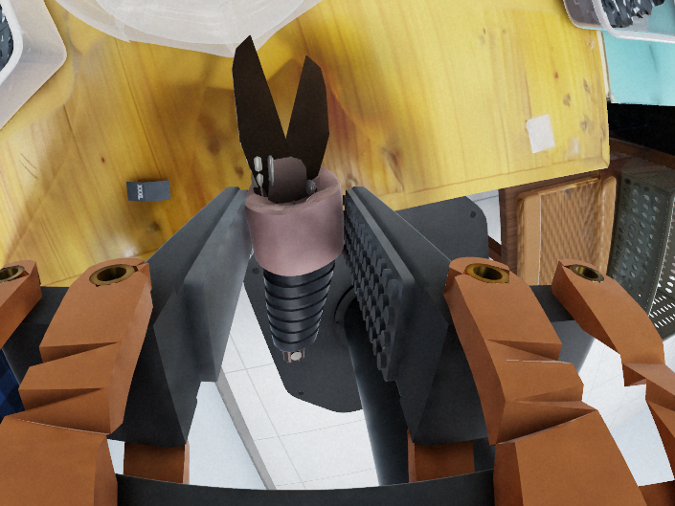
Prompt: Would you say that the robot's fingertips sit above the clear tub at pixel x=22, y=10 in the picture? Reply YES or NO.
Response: NO.

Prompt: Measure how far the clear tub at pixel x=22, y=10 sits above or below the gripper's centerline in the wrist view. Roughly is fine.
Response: The gripper's vertical error to the clear tub at pixel x=22, y=10, expressed in its own frame, is 12 centimeters up.

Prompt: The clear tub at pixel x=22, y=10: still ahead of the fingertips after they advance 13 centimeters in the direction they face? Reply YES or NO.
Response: NO

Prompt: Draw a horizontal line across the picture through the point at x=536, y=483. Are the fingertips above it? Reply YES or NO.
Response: YES.

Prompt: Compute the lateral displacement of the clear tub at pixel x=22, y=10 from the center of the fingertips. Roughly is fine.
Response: The left/right displacement of the clear tub at pixel x=22, y=10 relative to the tool tip is 16 centimeters left.

